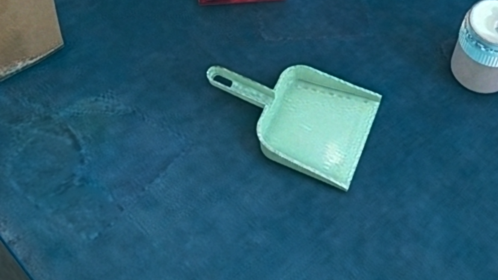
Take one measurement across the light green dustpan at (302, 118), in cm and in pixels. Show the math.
Actual size ≈ 17.6 cm
Edges: (210, 82), (364, 143)
Apparent size = √((364 − 210)² + (143 − 82)²) = 166 px
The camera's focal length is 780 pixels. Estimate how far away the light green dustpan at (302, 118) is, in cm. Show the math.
Depth = focal length × actual size / apparent size = 780 × 17.6 / 166 = 82.7 cm
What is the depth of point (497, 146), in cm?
83.3
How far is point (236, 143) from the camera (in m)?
0.81
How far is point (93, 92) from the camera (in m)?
0.84
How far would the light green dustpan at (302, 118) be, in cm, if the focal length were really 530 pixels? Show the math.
Depth = focal length × actual size / apparent size = 530 × 17.6 / 166 = 56.2 cm
